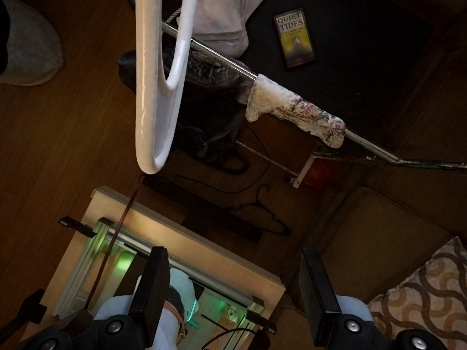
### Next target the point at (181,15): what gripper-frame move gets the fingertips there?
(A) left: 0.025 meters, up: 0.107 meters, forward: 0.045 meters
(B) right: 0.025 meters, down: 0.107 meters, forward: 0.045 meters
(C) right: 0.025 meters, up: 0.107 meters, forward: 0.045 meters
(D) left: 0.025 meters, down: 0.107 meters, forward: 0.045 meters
(A)

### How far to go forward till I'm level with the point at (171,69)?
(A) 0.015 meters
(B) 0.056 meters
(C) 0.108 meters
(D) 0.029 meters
(D)

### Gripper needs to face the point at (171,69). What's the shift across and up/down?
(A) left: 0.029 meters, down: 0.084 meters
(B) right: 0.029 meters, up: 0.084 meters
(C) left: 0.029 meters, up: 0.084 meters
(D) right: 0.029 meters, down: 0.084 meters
(C)

